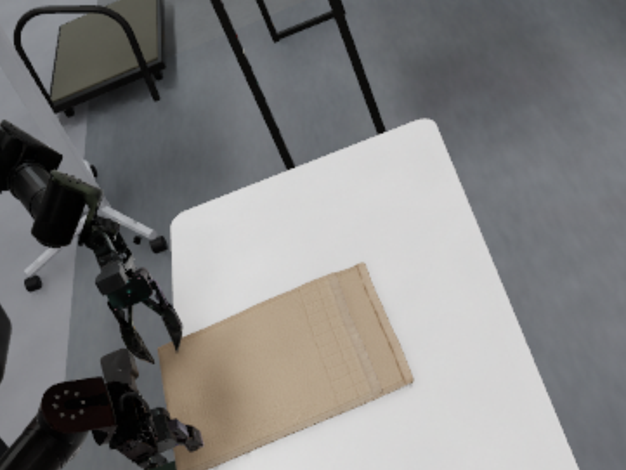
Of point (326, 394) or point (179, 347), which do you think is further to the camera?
point (179, 347)

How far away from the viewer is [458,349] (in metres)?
1.684

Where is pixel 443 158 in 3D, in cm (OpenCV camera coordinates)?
(25.2, -14.8, 207.1)

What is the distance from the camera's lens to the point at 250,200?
2.202 metres

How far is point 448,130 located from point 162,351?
1.855 metres

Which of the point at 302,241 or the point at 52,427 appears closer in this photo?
the point at 52,427

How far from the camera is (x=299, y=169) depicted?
222.3cm

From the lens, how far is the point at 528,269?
9.576 ft

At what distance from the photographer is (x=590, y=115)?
3337mm

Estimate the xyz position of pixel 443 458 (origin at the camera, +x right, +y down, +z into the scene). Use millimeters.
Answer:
(191, 330, 1533)

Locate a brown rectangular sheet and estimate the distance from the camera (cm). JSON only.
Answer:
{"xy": [229, 392], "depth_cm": 178.4}

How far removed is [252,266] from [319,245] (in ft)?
0.461

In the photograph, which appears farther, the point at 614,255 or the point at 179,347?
the point at 614,255

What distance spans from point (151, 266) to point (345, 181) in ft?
5.124

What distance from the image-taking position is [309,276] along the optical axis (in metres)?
1.948

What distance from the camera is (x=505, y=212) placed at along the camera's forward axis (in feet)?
10.268

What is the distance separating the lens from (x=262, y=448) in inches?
65.70

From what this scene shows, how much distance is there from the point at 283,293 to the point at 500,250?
123.4 centimetres
